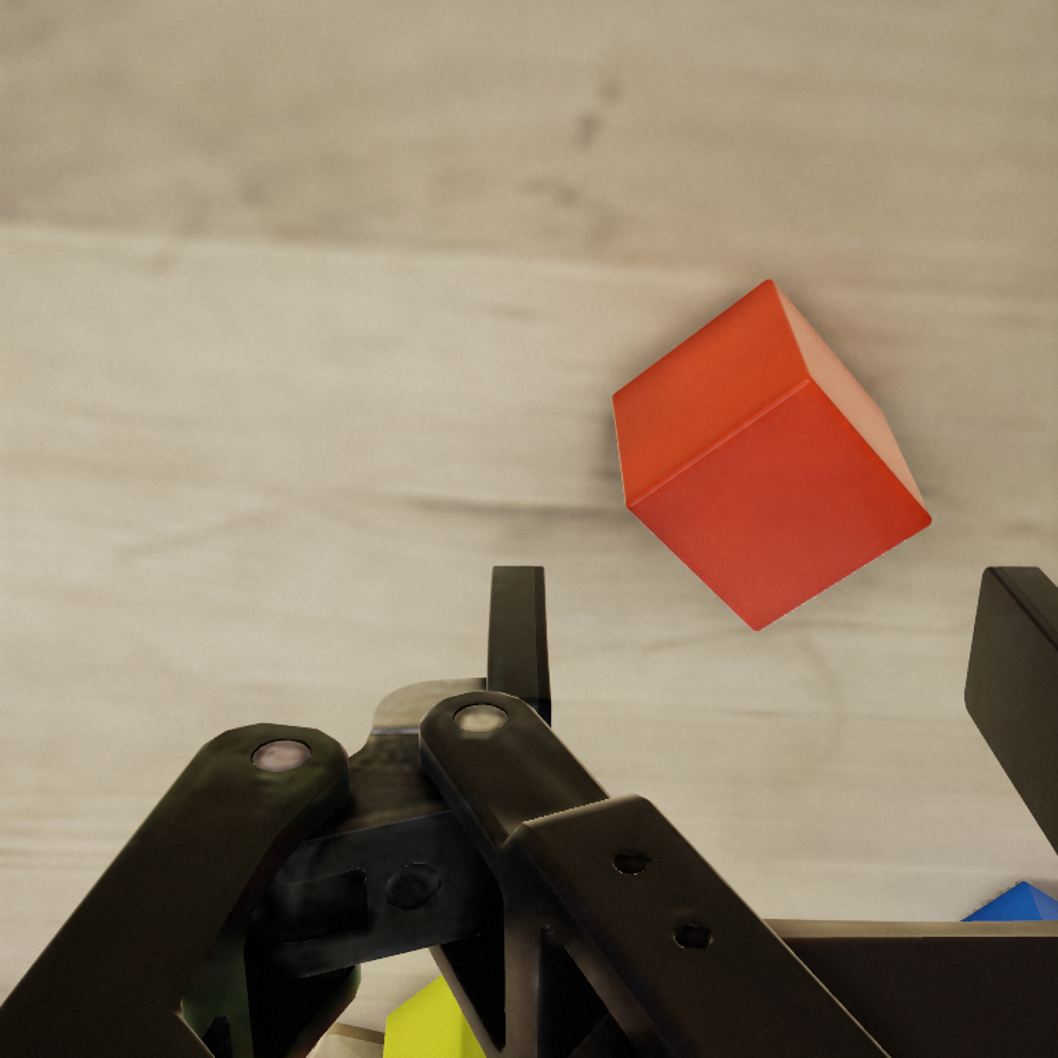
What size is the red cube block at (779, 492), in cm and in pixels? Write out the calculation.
True span ≈ 4.1 cm
Edges: (671, 349), (843, 578)
Apparent span = √((843 - 671)² + (578 - 349)²) = 286 px
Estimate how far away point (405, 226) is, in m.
0.17
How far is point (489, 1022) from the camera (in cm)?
11.3
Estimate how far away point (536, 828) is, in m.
0.10
